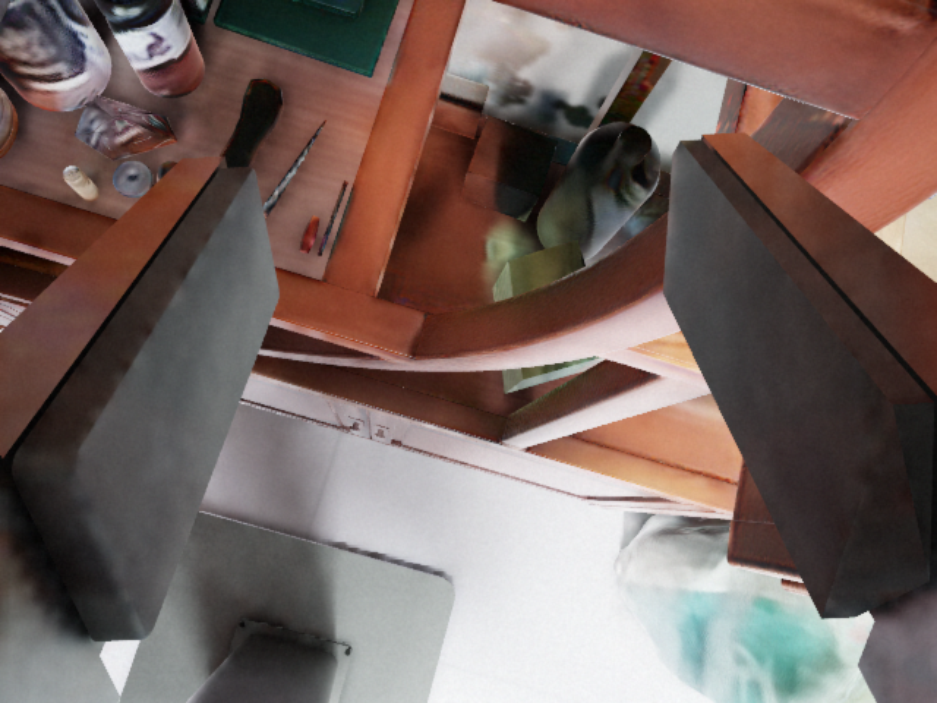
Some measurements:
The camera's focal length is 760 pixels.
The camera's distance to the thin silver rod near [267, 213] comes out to 18 in.
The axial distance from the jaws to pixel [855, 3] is 2 in.
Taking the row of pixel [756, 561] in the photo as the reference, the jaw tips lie above it.
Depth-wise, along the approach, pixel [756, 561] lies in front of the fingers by 5 in.
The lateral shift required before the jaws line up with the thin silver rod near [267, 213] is 5 in to the left.
